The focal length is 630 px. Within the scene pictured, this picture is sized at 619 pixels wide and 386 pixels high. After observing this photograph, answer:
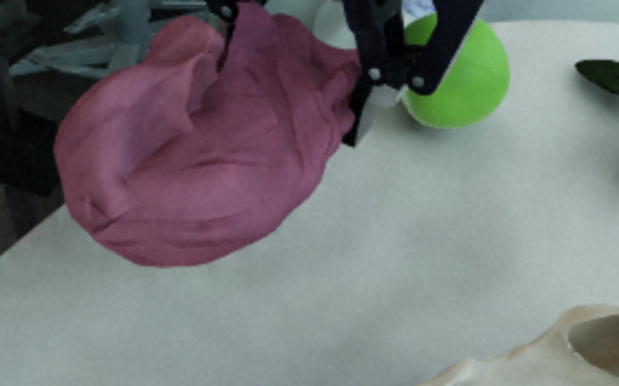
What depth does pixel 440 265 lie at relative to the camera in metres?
0.323

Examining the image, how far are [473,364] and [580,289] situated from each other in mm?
128

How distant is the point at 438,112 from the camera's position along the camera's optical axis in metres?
0.361

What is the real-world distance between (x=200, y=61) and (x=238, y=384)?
0.431ft

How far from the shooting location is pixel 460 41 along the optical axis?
0.220 metres

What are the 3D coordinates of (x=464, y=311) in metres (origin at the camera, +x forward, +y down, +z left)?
(0.305, 0.057, -0.077)

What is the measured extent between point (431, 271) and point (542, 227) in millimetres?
78

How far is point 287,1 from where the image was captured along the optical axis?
1654mm

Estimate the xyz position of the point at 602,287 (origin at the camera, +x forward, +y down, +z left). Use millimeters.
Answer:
(321, 51, -156)

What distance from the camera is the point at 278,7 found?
168.2cm

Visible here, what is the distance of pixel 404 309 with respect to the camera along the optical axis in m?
0.304

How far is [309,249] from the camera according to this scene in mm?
324

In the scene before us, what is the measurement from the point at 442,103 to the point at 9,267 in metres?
0.224

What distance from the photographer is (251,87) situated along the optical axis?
25.0 centimetres

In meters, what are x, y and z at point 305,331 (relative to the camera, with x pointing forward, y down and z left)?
(0.293, 0.060, -0.001)

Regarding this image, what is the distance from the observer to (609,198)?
0.368m
